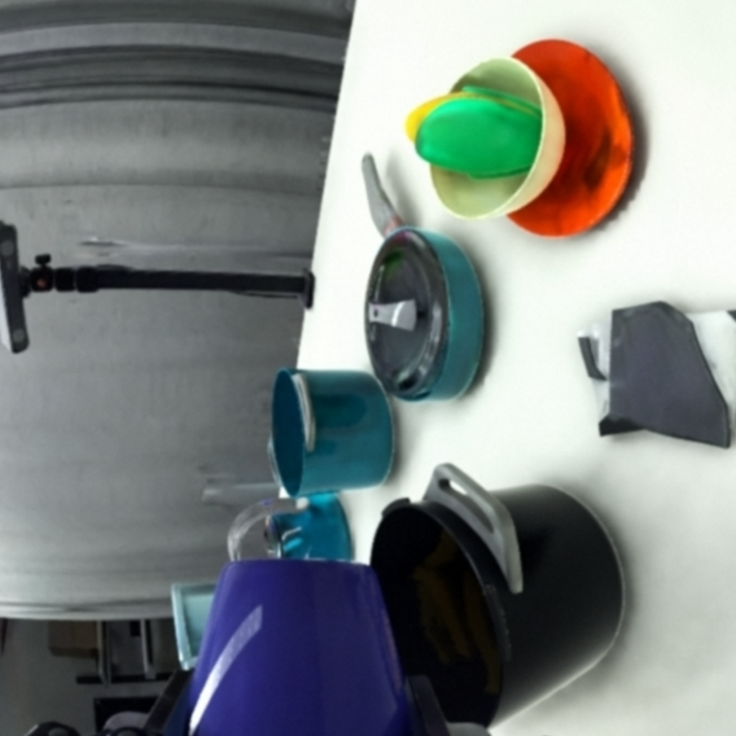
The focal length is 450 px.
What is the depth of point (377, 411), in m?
0.361
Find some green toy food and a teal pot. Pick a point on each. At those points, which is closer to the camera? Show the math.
Green toy food: pixel (493, 150), depth ~ 17.1 cm
Teal pot: pixel (328, 434), depth ~ 34.2 cm
Depths: 17.1 < 34.2
Closer: green toy food
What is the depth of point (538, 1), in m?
0.170
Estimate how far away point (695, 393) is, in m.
0.122
